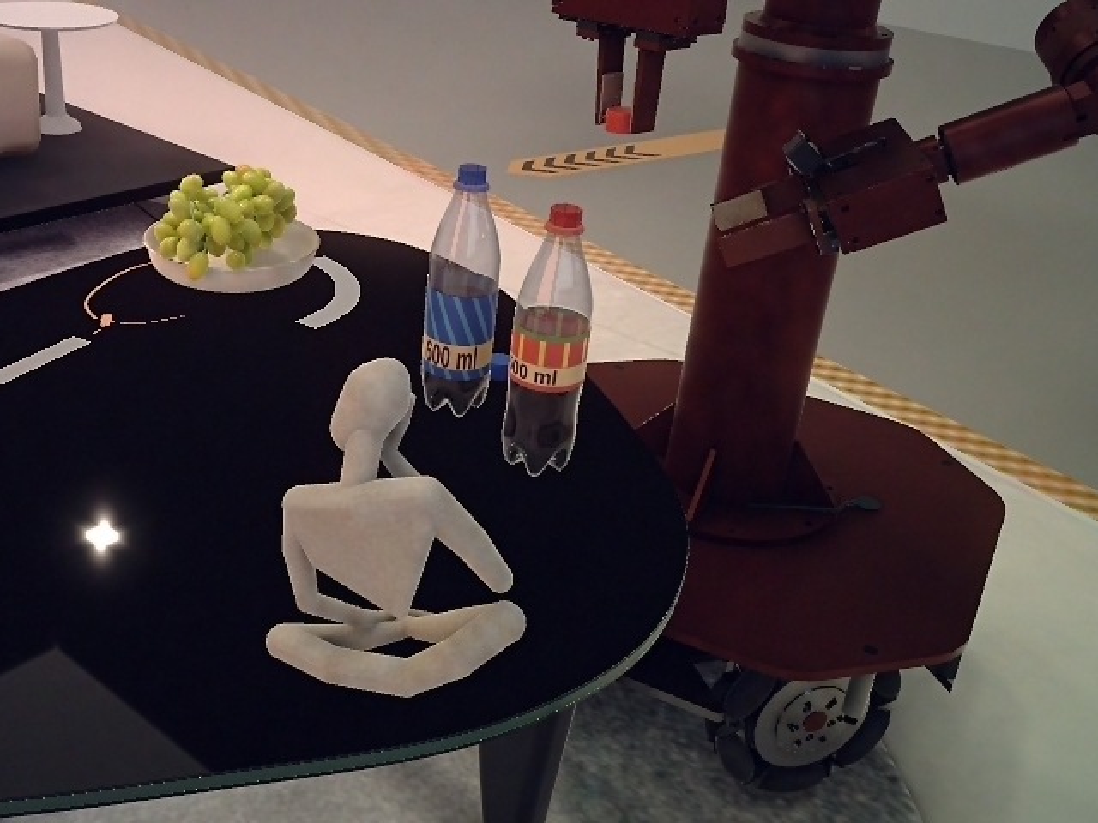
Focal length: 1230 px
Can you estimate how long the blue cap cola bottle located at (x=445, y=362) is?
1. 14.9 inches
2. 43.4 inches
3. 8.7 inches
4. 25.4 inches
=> 3. 8.7 inches
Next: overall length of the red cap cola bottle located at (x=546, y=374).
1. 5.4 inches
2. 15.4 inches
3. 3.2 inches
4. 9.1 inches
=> 4. 9.1 inches
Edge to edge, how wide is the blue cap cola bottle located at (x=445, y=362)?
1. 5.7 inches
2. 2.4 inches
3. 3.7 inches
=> 2. 2.4 inches
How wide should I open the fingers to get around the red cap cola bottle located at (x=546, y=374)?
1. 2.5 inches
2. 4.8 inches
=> 1. 2.5 inches
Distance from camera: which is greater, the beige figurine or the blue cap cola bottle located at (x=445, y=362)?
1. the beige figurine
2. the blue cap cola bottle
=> 2. the blue cap cola bottle
